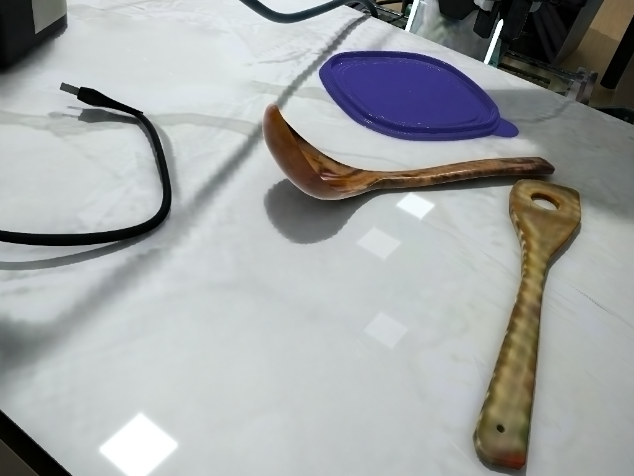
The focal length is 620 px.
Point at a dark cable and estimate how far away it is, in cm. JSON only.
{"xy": [260, 7], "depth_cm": 48.8}
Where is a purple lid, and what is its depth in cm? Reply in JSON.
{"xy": [453, 114], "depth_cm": 60.4}
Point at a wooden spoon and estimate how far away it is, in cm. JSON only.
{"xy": [340, 176], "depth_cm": 48.1}
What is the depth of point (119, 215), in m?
0.411
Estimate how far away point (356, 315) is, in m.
0.378
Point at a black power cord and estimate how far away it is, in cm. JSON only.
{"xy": [97, 96], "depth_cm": 48.7}
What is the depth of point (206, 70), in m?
0.595
